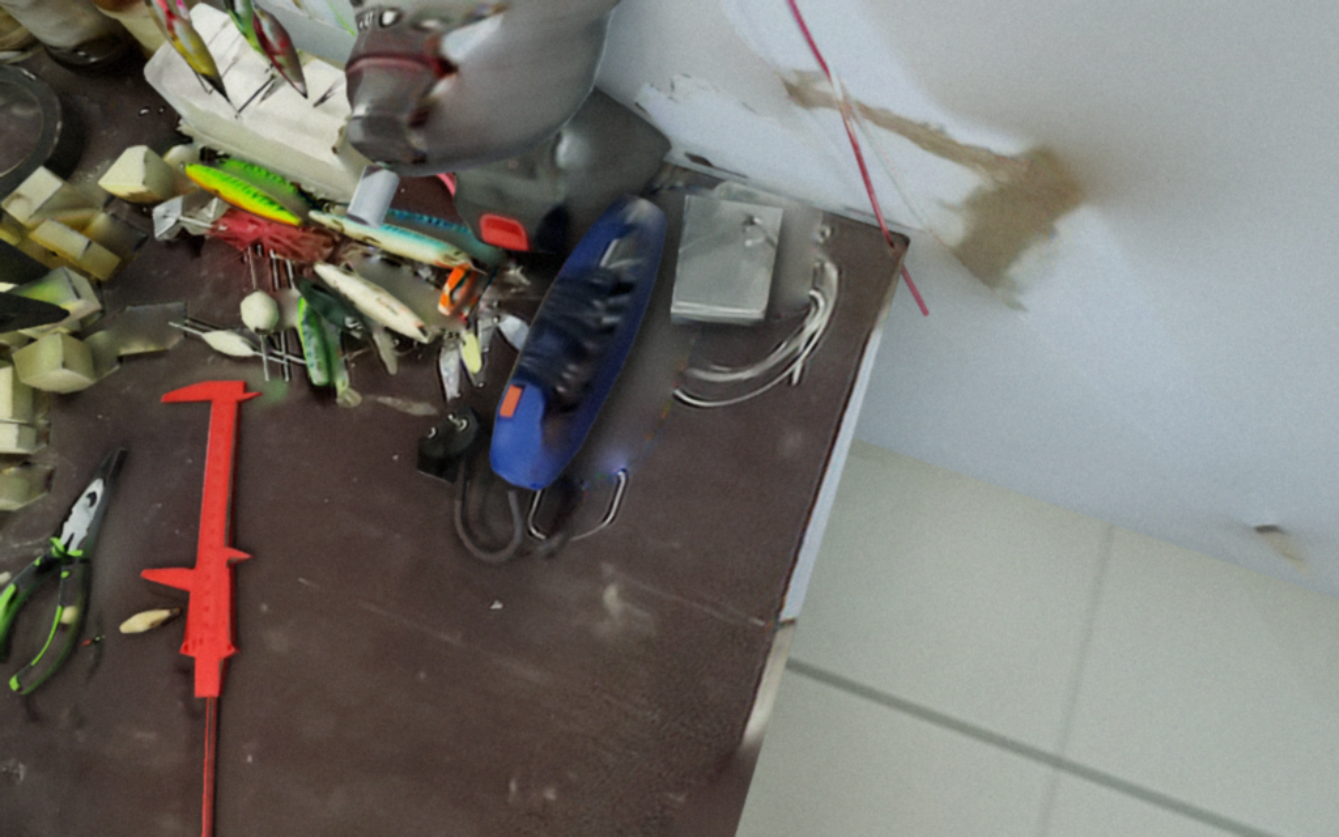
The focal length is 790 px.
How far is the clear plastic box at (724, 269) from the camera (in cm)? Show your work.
Real size ~ 8.7 cm
Endpoints: (717, 324), (734, 201)
Size in the image = sqrt((734 - 717)**2 + (324 - 201)**2) = 124 px
Depth = focal length * real size / size in the image = 790 * 8.7 / 124 = 55.4 cm
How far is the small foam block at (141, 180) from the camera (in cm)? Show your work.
Real size ~ 4.2 cm
Endpoints: (125, 202), (160, 157)
Size in the image = sqrt((160 - 125)**2 + (202 - 157)**2) = 57 px
Depth = focal length * real size / size in the image = 790 * 4.2 / 57 = 58.2 cm
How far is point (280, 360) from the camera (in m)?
0.55
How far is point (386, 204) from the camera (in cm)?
36.1
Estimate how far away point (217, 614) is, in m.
0.50
